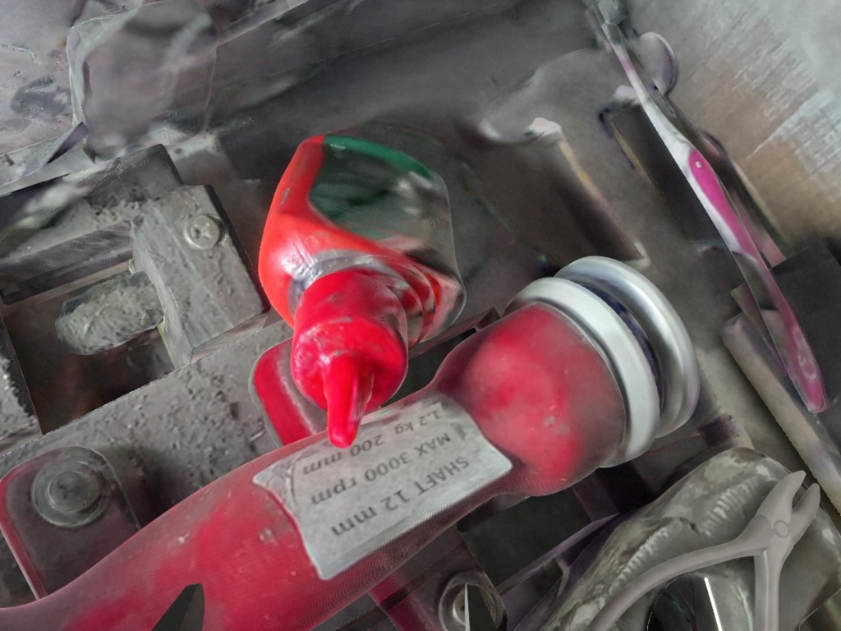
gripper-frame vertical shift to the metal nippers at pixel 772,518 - 5.9 centimeters down
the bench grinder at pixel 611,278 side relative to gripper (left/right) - Right
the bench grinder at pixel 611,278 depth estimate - 23.5 centimeters
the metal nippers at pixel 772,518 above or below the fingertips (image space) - Above
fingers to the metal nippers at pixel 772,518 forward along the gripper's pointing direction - 8.5 centimeters
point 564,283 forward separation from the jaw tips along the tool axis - 11.1 centimeters
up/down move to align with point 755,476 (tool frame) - 6.0 centimeters down
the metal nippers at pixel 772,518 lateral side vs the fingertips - Right
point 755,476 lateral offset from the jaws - 10.9 centimeters right
